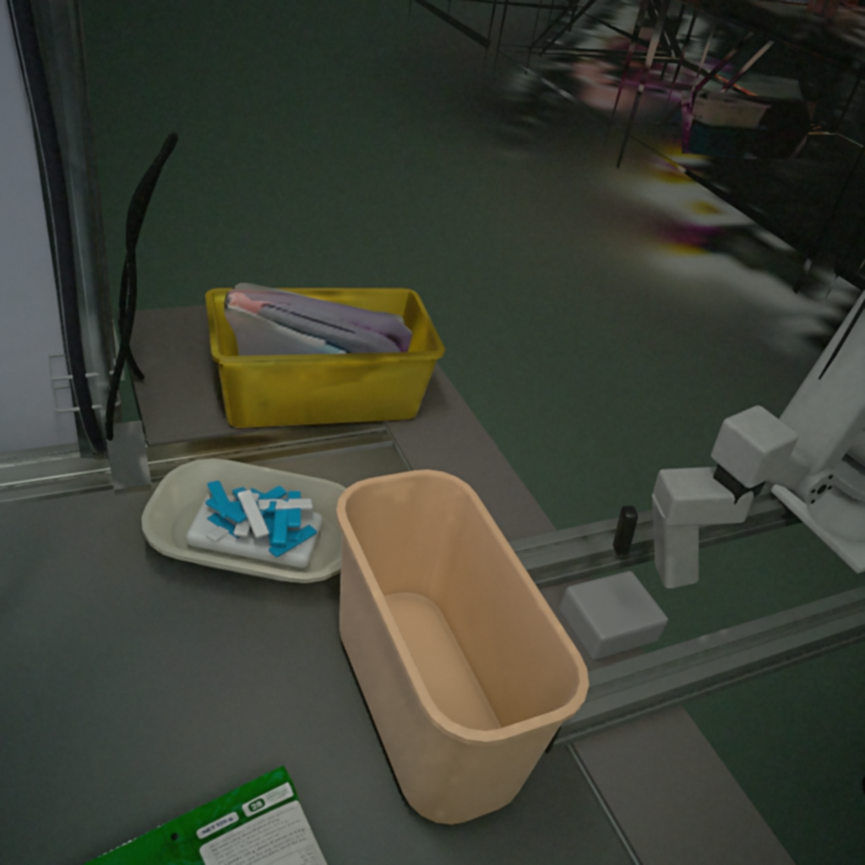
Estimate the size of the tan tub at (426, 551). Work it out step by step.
Actual size ≈ 20.2 cm
Opposite edges: (392, 474), (518, 790)
Size in pixels = sqrt((518 - 392)^2 + (790 - 474)^2) = 340 px
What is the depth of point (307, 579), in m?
0.56
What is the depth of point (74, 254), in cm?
55.7
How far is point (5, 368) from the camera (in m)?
0.61
